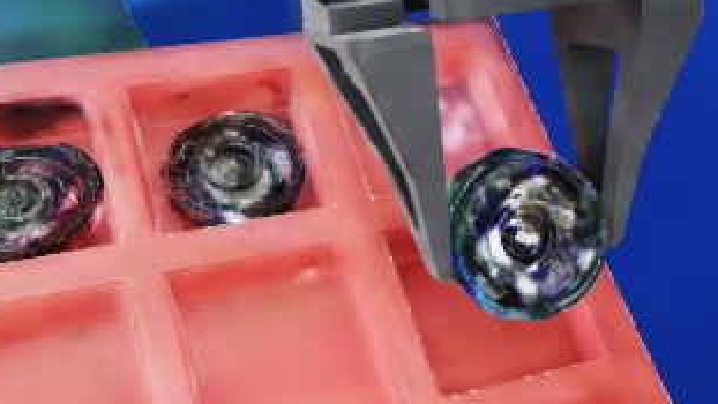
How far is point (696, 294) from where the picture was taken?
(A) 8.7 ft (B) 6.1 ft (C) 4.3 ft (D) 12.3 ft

(C)

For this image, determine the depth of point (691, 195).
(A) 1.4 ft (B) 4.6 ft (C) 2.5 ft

(B)

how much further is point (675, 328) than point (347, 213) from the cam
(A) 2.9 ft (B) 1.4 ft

(A)

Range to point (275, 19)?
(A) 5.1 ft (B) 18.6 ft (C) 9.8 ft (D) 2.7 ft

(A)

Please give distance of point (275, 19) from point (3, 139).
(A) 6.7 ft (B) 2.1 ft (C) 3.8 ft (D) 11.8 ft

(C)

